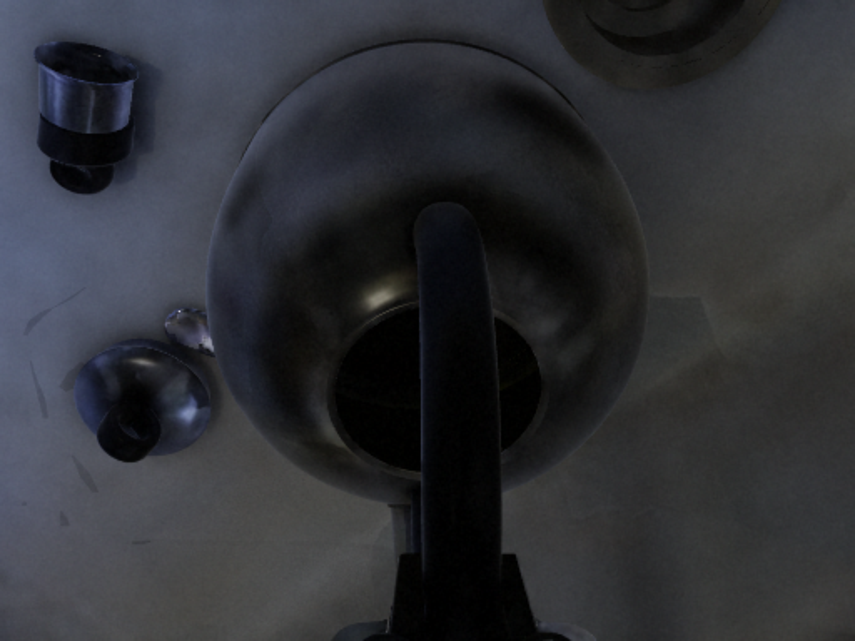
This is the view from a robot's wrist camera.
From the wrist cam's viewpoint, getting the tool on the small black silver cylinder means going up.
With the gripper as reference, the small black silver cylinder sits to the left.
Ignoring sideways offset, the small black silver cylinder is ahead of the fingertips along the approach axis by 14 cm.
